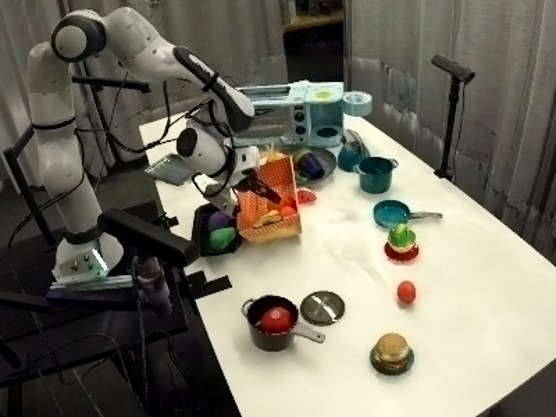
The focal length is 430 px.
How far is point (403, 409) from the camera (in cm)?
81.7
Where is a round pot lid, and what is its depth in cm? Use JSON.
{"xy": [312, 312], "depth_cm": 103.5}
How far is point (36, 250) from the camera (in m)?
1.319
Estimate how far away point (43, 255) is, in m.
1.299
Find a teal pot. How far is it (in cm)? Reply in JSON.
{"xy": [369, 168], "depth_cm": 145.7}
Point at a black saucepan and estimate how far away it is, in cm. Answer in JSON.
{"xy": [280, 342], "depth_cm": 92.5}
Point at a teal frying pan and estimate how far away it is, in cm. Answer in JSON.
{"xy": [384, 211], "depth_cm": 132.6}
